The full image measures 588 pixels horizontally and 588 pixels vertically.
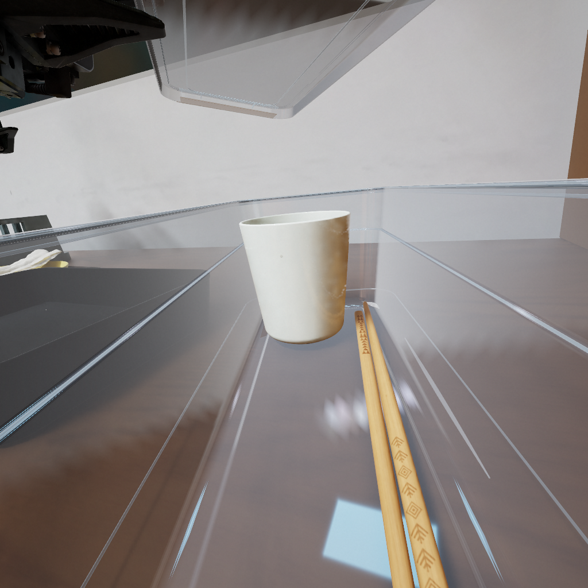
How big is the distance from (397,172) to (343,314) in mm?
409

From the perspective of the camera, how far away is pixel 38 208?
0.881 m

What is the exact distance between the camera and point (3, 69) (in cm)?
17.0

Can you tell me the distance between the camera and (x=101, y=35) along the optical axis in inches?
7.67

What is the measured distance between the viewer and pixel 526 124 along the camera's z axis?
0.466 meters

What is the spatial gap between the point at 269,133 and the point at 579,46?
1.490ft

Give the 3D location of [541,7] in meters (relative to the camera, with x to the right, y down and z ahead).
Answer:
(0.324, -0.375, 0.423)

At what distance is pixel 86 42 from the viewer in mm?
197

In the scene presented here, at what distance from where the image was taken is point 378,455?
12.0 centimetres

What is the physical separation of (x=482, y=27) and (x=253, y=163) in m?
0.402

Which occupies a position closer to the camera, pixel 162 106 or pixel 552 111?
pixel 552 111

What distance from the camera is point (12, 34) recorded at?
166 mm

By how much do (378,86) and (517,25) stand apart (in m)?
0.187

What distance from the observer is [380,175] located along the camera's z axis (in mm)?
555

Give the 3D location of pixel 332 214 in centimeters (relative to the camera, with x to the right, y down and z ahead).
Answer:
(2.9, -5.9, 24.0)

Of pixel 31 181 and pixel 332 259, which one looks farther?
pixel 31 181

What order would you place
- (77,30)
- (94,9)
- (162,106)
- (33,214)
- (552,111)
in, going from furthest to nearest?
(33,214) → (162,106) → (552,111) → (77,30) → (94,9)
